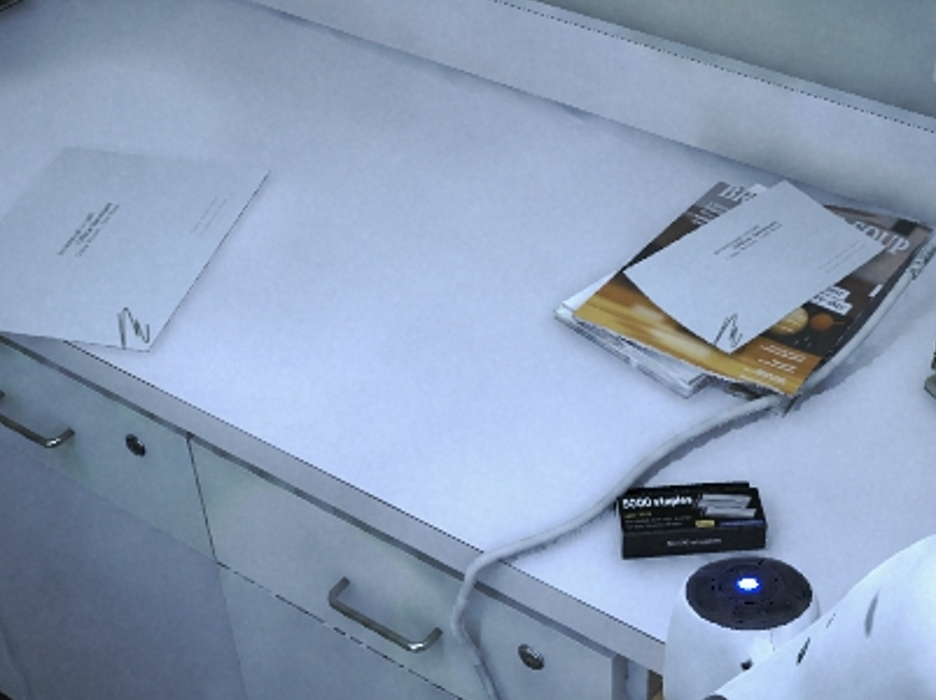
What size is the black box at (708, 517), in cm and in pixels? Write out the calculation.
Real size ~ 11.3 cm
Edges: (616, 524), (765, 514)
Apparent size = sqrt((765 - 616)**2 + (524 - 514)**2) = 149 px
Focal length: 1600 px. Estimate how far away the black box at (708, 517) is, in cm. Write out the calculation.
Depth = focal length * real size / apparent size = 1600 * 11.3 / 149 = 121.3 cm
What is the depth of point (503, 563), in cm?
122.4
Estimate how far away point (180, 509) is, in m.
1.505
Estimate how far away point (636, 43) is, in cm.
163.1
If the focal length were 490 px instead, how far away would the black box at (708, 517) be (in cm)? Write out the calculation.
Depth = focal length * real size / apparent size = 490 * 11.3 / 149 = 37.2 cm
